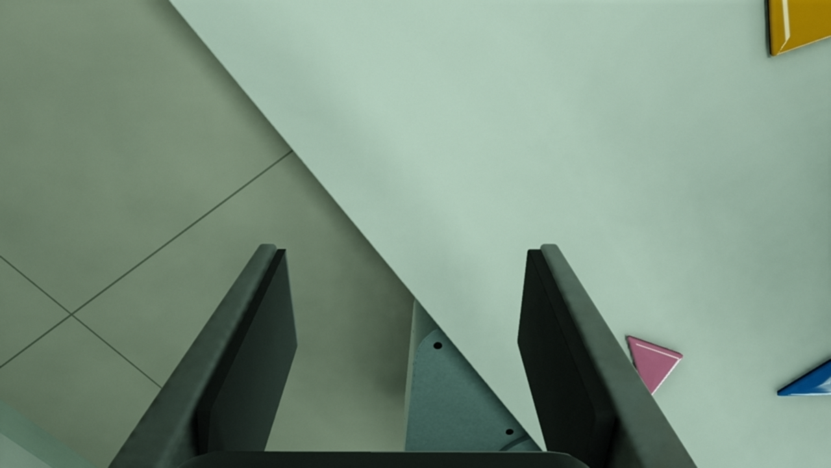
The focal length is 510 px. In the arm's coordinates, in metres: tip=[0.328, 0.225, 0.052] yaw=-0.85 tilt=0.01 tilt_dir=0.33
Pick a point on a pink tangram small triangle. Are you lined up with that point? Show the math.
Pink tangram small triangle: pixel (652, 369)
Spot straight below the gripper: (410, 186)
Offset right in the image ≈ 0.110 m
Offset up in the image ≈ -0.087 m
Image right, in the arm's axes = (cos(yaw), sin(yaw)) = (cos(-0.85), sin(-0.85)) = (0.660, -0.751)
Image up, in the arm's axes = (-sin(yaw), cos(yaw)) = (0.751, 0.660)
Move = offset right * image right + offset up * image up = 0.110 * (0.660, -0.751) + (-0.087) * (0.751, 0.660) = (0.007, -0.140) m
New position = tip + move = (0.328, 0.225) + (0.007, -0.140) = (0.335, 0.085) m
Length of the move = sqrt(0.007^2 + (-0.140)^2) = 0.140 m
Lined up (within 0.02 m)? 0.140 >= 0.02, so no
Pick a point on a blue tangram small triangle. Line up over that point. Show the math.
Blue tangram small triangle: pixel (816, 387)
Spot straight below the gripper: (410, 186)
Offset right in the image ≈ 0.188 m
Offset up in the image ≈ -0.098 m
Image right, in the arm's axes = (cos(yaw), sin(yaw)) = (cos(-0.85), sin(-0.85)) = (0.660, -0.751)
Image up, in the arm's axes = (-sin(yaw), cos(yaw)) = (0.751, 0.660)
Move = offset right * image right + offset up * image up = 0.188 * (0.660, -0.751) + (-0.098) * (0.751, 0.660) = (0.050, -0.206) m
New position = tip + move = (0.328, 0.225) + (0.050, -0.206) = (0.378, 0.019) m
Length of the move = sqrt(0.050^2 + (-0.206)^2) = 0.212 m
Lined up to begin with (within 0.02 m)? 0.212 >= 0.02, so no
